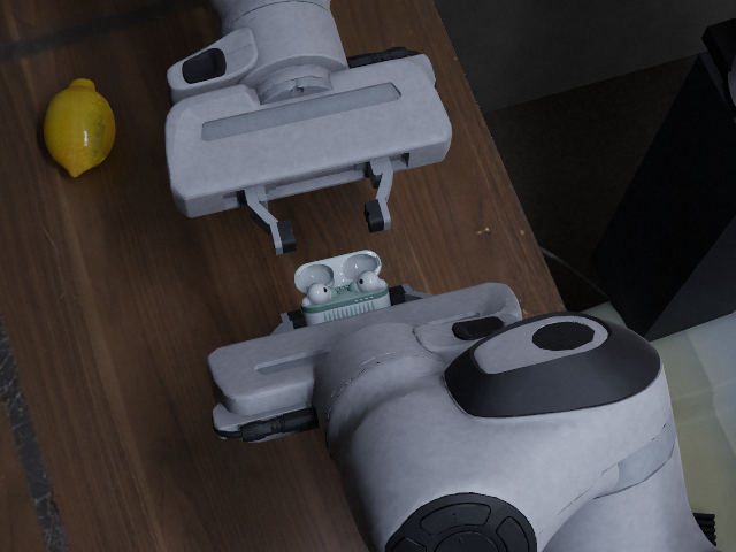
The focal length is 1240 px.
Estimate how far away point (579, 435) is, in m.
0.607
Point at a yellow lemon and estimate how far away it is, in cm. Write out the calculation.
Location: (81, 125)
Opposite edges: (55, 95), (103, 160)
Apparent size = √((103 - 55)² + (160 - 95)²) = 81 px
Physical size ≈ 7.0 cm
Distance = focal length × physical size / apparent size = 1240 × 7.0 / 81 = 107.2 cm
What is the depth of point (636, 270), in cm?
153.9
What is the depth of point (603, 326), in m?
0.648
